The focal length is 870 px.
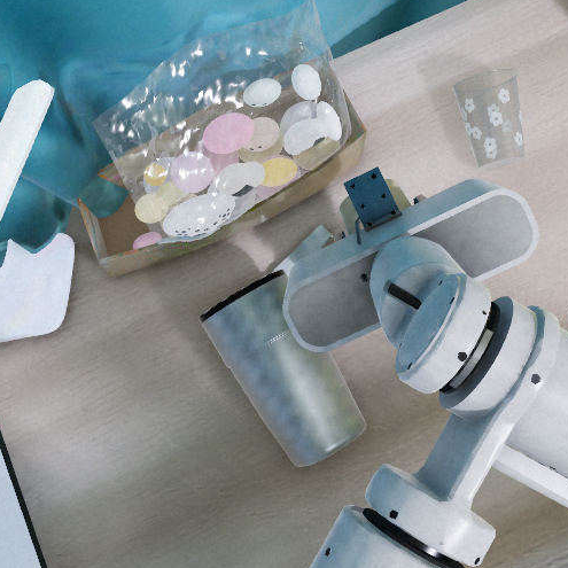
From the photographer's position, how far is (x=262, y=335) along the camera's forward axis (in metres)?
0.73

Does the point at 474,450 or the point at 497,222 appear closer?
the point at 474,450

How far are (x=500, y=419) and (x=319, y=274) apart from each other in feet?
0.61

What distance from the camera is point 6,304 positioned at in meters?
0.78

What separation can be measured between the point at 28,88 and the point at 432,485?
1.099 ft

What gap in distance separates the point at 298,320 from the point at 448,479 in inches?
7.20

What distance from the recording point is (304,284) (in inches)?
21.32

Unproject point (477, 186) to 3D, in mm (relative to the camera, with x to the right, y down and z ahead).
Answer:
(125, -63, 562)

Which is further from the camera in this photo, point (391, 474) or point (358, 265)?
point (358, 265)

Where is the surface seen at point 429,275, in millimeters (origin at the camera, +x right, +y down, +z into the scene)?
(73, -4, 436)

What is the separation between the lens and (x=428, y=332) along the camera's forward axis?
38.5cm

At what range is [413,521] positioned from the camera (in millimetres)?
377

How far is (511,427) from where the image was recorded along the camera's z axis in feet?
1.25

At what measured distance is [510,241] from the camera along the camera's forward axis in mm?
532

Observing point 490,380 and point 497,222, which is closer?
point 490,380

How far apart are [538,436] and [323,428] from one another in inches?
13.88

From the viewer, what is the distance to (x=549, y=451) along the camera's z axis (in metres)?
0.39
